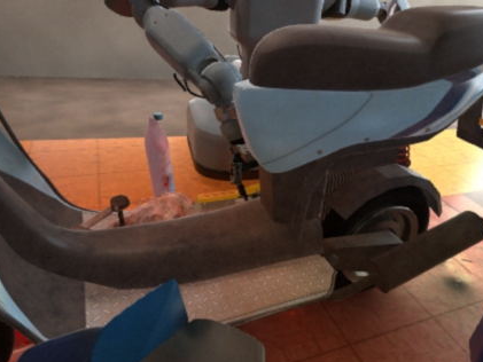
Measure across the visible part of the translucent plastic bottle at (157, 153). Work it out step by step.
True size ≈ 8.1 cm
Endpoints: (146, 156), (169, 151)
Apparent size = sqrt((169 - 146)^2 + (156 - 151)^2) = 24 px
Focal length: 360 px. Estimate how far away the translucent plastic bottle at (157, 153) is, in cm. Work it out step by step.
Distance = focal length * true size / apparent size = 360 * 8.1 / 24 = 121.5 cm
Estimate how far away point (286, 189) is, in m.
0.72
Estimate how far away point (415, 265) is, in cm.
84.9
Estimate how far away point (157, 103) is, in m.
2.43
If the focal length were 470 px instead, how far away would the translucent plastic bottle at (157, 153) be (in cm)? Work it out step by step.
Distance = focal length * true size / apparent size = 470 * 8.1 / 24 = 158.6 cm
